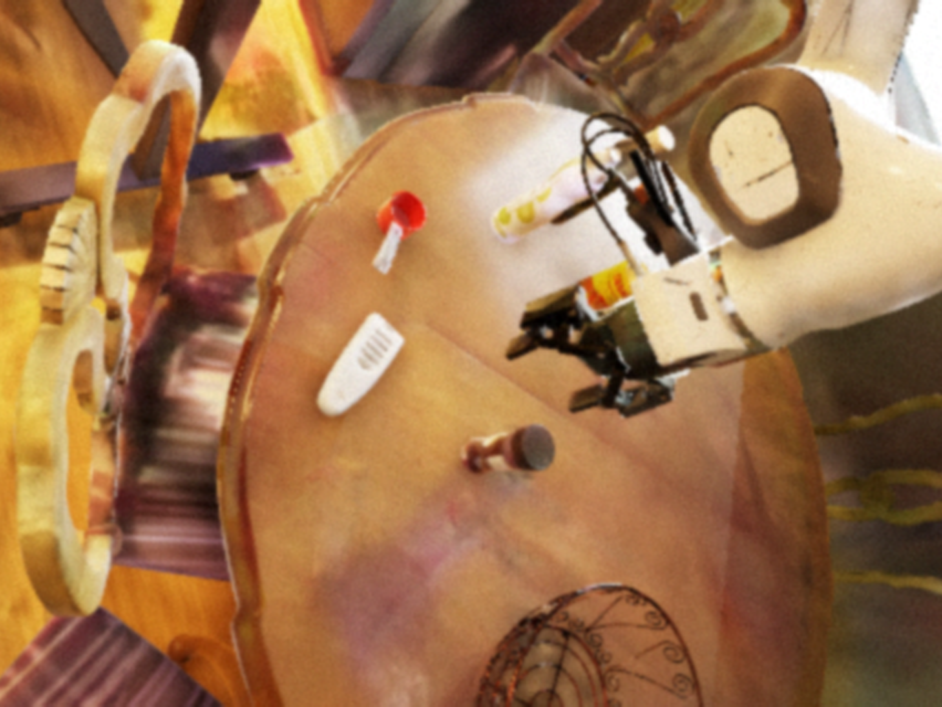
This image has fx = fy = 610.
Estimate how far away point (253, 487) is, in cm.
59.1
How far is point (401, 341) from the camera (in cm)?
70.4
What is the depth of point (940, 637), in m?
1.615
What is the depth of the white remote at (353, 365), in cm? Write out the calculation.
Actual size: about 4.7 cm
Endpoints: (340, 356), (375, 381)
Size in pixels = sqrt((375 - 340)^2 + (381 - 356)^2) = 43 px
Depth = focal length * actual size / size in pixels = 610 * 4.7 / 43 = 66.7 cm
